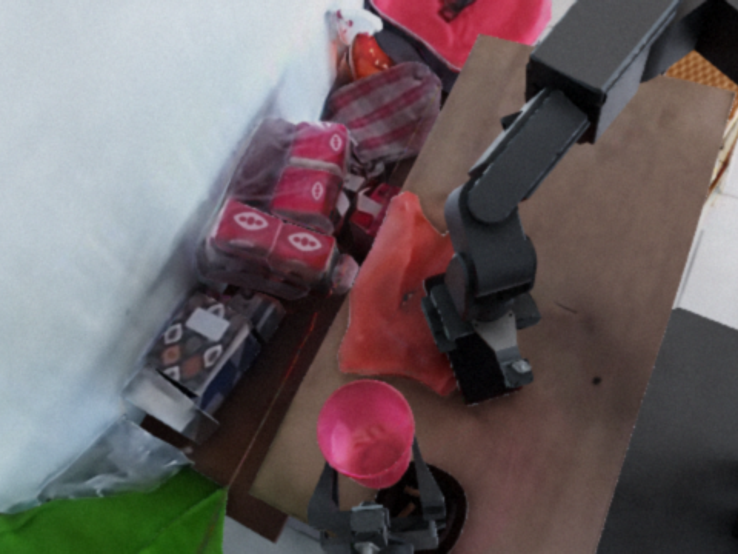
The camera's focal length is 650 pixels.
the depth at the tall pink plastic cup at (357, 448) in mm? 708 millimetres
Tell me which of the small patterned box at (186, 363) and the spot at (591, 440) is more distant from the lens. The small patterned box at (186, 363)
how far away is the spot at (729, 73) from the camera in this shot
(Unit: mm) 689 millimetres
